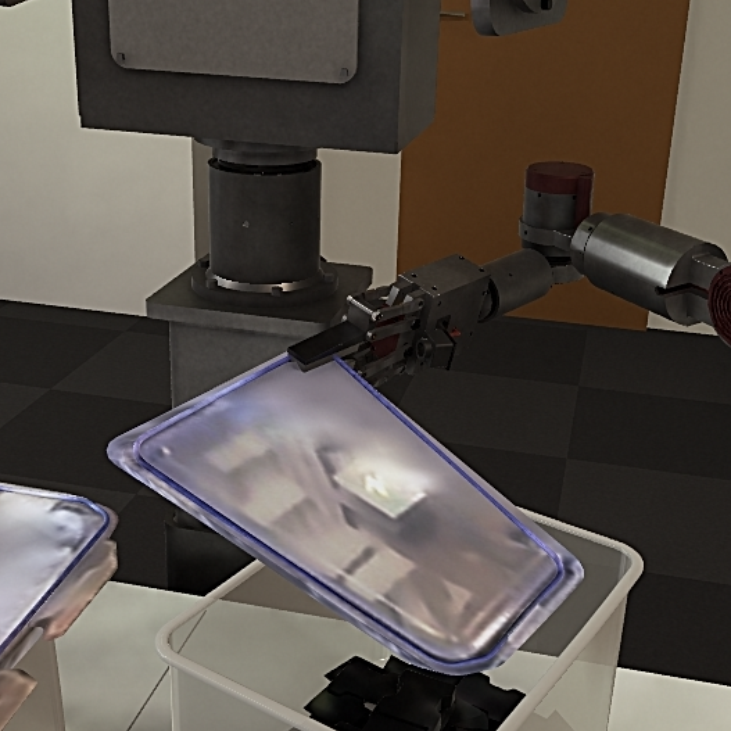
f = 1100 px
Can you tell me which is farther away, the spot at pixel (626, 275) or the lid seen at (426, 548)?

The spot at pixel (626, 275) is farther.

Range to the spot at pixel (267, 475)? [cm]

Its depth is about 72.6 cm.

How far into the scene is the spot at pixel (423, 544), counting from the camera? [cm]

About 70.1 cm.

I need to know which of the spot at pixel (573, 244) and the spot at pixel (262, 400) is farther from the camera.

Farther: the spot at pixel (573, 244)

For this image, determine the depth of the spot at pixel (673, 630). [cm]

223.4 cm.

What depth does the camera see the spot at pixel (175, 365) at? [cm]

Looks like 99.6 cm.

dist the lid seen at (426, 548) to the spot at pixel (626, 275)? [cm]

I'd say 36.3 cm.

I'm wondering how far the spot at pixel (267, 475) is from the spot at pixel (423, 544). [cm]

Around 11.3 cm, point to point.

